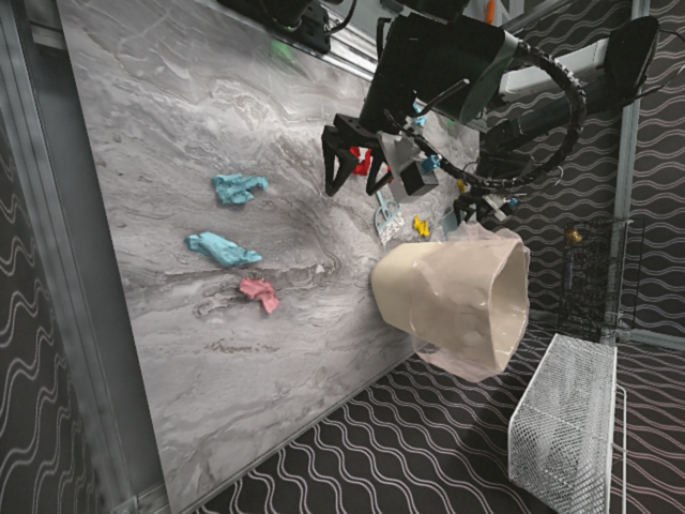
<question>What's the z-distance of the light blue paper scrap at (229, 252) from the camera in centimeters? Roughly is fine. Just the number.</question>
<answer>35</answer>
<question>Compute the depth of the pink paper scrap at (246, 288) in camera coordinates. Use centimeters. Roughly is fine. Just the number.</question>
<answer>36</answer>
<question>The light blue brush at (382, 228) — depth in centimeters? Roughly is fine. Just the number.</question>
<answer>58</answer>
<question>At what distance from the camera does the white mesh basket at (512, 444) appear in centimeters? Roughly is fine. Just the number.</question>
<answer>36</answer>
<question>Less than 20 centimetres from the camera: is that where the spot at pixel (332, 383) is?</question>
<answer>no</answer>
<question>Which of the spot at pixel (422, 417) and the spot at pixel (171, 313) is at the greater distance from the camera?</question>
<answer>spot at pixel (422, 417)</answer>
